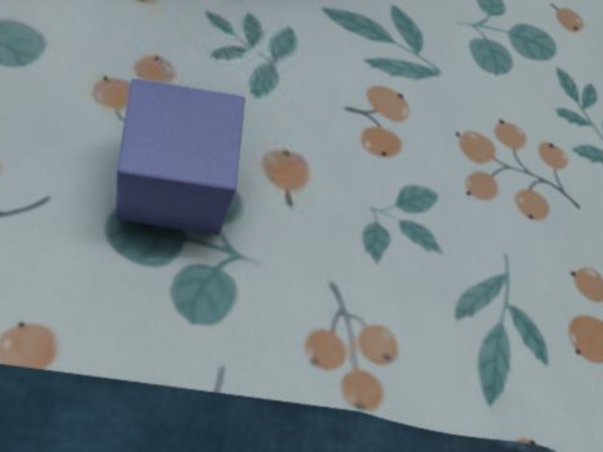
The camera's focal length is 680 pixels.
Query: camera to the purple cube near column 194, row 134 distance pls
(in cm) Round it. Format: JSON
Result: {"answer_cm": 31}
Query: Find the depth of the point at column 238, row 310. (in cm) Round it. Format: JSON
Result: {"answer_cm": 33}
Query: From the purple cube near column 194, row 134, how far is the point at column 323, row 392 in cm? Round it. Format: JSON
Result: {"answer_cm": 14}
Query: From the camera's point of view, which is nearer: the point at column 81, row 114 or the point at column 553, row 121? Format: JSON
Result: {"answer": "point at column 81, row 114"}
Query: From this vantage point, how far off is the point at column 323, row 392 in cm? Round it. Format: JSON
Result: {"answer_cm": 33}
